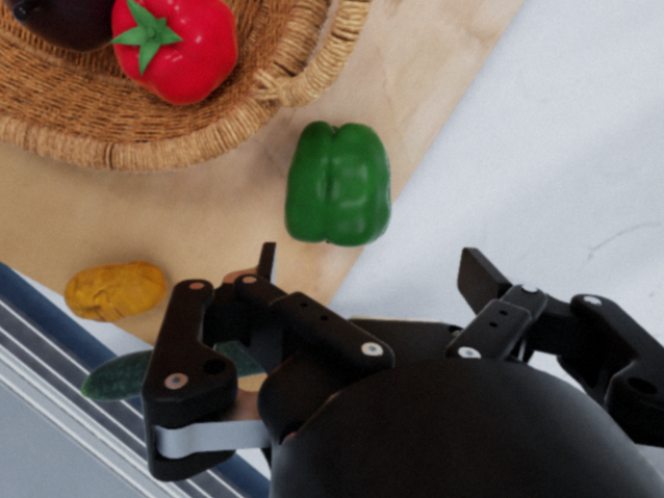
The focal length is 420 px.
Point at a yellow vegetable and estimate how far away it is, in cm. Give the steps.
Pixel: (91, 295)
Edge pixels: (63, 298), (167, 286)
Apparent size = √((167 - 63)² + (298 - 286)²) = 105 px
True size ≈ 8.7 cm
Distance = focal length · true size / apparent size = 420 · 8.7 / 105 = 34.8 cm
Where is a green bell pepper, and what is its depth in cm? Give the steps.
Pixel: (330, 165)
Edge pixels: (335, 245), (342, 124)
Apparent size = √((342 - 335)² + (245 - 124)²) = 121 px
True size ≈ 7.9 cm
Distance = focal length · true size / apparent size = 420 · 7.9 / 121 = 27.4 cm
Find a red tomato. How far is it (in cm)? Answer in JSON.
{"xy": [172, 31], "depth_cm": 24.7}
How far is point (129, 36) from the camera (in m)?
0.251
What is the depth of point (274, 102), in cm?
23.5
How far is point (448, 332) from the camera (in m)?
0.129
